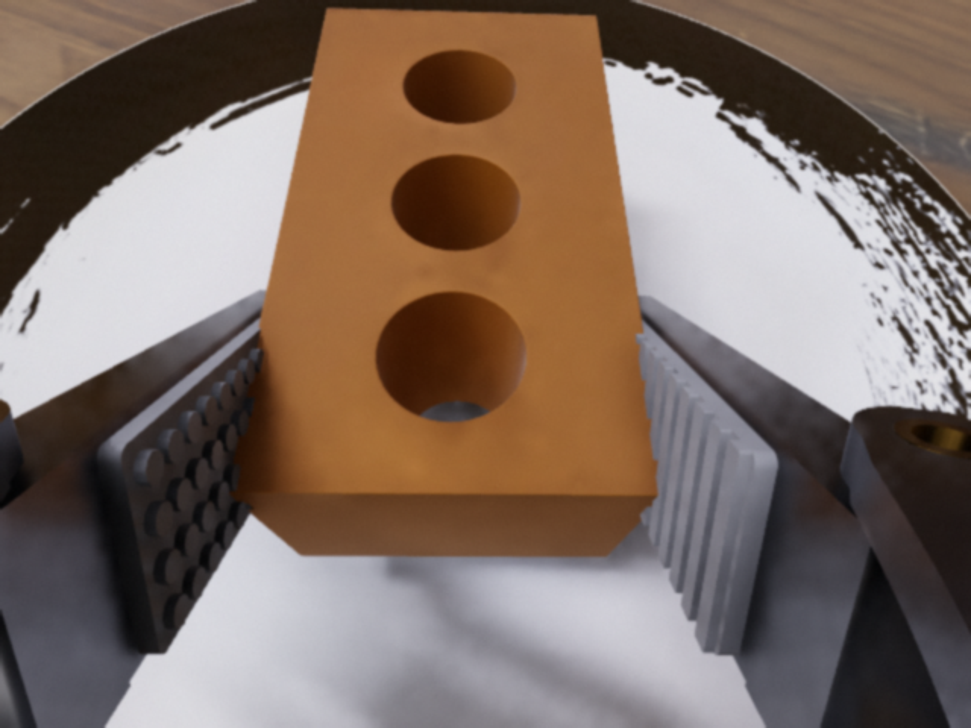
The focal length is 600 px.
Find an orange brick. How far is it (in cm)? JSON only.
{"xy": [434, 279], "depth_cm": 8.6}
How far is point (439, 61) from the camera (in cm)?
11.3
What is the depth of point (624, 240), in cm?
9.1
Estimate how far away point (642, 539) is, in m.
0.125
